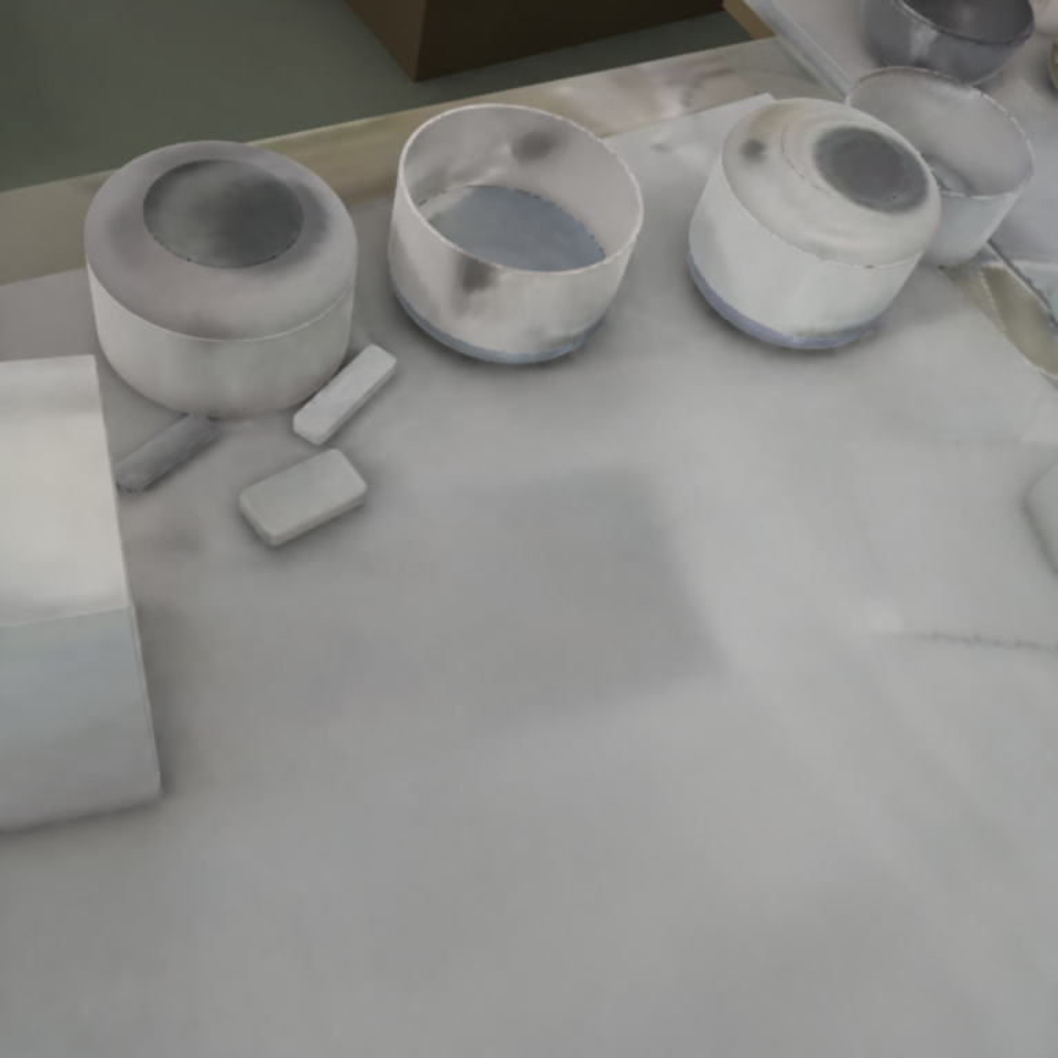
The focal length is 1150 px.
### The pale grey rectangular block near (310,498) — how long is it?
0.062 m

### Width of the pale grey rectangular block near (310,498) greater than 0.052 m?
No

### What's the actual width of the squat off-white cylinder near (266,232)?
0.139 m

### Quick check: width of the open white round container near (484,199)?
0.136 m

### Tell me the distance from the viewpoint to the squat white cylinder near (814,153).
0.693 m

